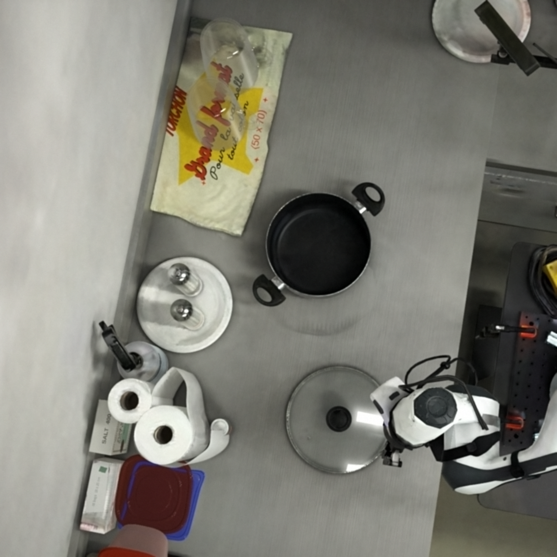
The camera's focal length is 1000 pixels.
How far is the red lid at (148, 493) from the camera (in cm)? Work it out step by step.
Real size ≈ 17.1 cm
Edge pixels: (117, 487), (190, 502)
Apparent size = √((190 - 117)² + (502 - 487)²) = 75 px
Depth = focal length · real size / apparent size = 1000 · 17.1 / 75 = 228.0 cm
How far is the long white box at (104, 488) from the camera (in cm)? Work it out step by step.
Real size ≈ 17.1 cm
Edge pixels: (96, 532), (111, 458)
Apparent size = √((111 - 96)² + (532 - 458)²) = 76 px
Depth = focal length · real size / apparent size = 1000 · 17.1 / 76 = 225.0 cm
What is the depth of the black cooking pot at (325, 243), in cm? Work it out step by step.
Real size ≈ 25.0 cm
Edge pixels: (268, 230), (369, 258)
Apparent size = √((369 - 268)² + (258 - 230)²) = 105 px
Depth = focal length · real size / apparent size = 1000 · 25.0 / 105 = 238.1 cm
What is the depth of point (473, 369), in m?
1.904
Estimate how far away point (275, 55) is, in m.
2.470
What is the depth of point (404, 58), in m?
2.454
